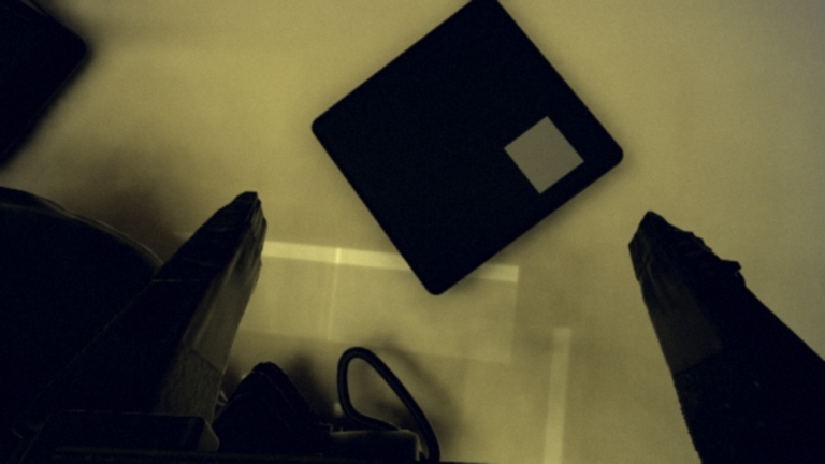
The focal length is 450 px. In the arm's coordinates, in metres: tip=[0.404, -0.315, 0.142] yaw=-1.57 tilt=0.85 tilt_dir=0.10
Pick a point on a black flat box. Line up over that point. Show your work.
Black flat box: pixel (477, 159)
Spot straight below the gripper: (453, 230)
Offset right in the image ≈ 0.009 m
Offset up in the image ≈ 0.030 m
Image right, in the arm's axes = (cos(yaw), sin(yaw)) = (cos(-1.57), sin(-1.57)) = (0.001, -1.000)
Image up, in the arm's axes = (-sin(yaw), cos(yaw)) = (1.000, 0.001)
Move = offset right × image right + offset up × image up = 0.009 × (0.001, -1.000) + 0.030 × (1.000, 0.001) = (0.030, -0.009) m
Target = tip + move = (0.404, -0.315) + (0.030, -0.009) = (0.434, -0.324) m
Distance to move = √(0.030² + (-0.009)²) = 0.031 m
Lined up before the move (within 0.02 m)? 0.031 ≥ 0.02, so no
